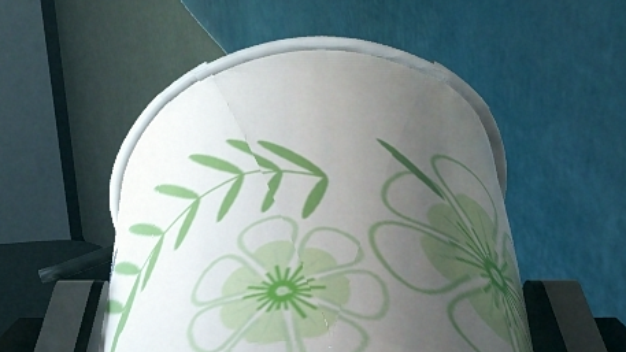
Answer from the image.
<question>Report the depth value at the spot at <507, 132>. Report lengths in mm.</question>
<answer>429 mm from the camera.</answer>
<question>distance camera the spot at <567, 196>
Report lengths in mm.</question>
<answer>400 mm.</answer>
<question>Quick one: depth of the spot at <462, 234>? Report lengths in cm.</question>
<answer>13.3 cm.</answer>
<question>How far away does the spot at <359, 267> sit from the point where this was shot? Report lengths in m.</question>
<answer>Depth: 0.119 m.</answer>
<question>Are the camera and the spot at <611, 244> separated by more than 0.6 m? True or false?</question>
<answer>false</answer>
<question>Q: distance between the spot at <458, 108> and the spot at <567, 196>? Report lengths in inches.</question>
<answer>Approximately 9.8 in.</answer>
